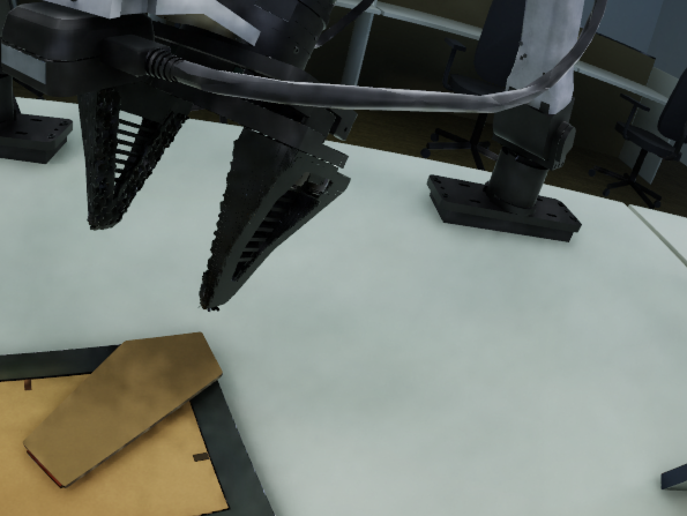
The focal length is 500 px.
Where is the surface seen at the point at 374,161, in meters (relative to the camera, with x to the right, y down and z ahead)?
(0.042, -0.128, 0.657)

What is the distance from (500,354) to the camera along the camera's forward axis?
0.39 metres

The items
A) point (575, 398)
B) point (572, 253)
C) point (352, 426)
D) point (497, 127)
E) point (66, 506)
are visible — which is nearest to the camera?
point (66, 506)

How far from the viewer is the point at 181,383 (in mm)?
271

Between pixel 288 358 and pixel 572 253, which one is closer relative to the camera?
pixel 288 358

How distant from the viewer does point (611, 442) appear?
1.077 feet

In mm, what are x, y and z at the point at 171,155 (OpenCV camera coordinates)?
(-195, -116, 540)

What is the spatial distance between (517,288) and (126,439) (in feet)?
1.25

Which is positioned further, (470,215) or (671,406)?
(470,215)

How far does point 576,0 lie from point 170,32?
0.39m

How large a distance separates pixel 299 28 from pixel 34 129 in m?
0.42

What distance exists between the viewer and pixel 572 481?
0.29m

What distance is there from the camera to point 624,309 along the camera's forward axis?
491mm

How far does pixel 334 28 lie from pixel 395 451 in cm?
24.9

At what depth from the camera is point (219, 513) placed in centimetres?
21.9

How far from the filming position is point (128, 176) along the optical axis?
229 millimetres

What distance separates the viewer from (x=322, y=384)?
32.4 cm

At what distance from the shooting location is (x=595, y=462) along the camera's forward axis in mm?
310

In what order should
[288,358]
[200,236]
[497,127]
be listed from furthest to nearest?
[497,127], [200,236], [288,358]

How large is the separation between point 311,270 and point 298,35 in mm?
261

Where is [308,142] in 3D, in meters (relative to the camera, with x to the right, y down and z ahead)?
(-0.011, -0.039, 0.165)

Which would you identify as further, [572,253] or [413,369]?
[572,253]

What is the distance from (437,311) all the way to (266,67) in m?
0.30
